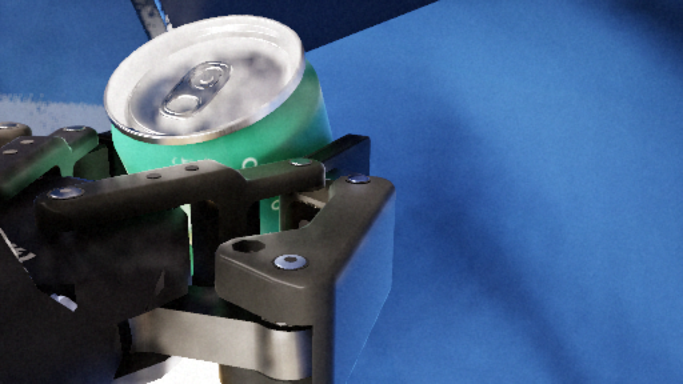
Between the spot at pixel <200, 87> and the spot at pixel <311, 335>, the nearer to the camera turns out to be the spot at pixel <311, 335>.
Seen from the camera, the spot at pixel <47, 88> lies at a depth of 36 cm.
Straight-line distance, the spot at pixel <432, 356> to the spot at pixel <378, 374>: 2 cm.
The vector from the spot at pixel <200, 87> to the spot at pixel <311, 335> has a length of 10 cm.
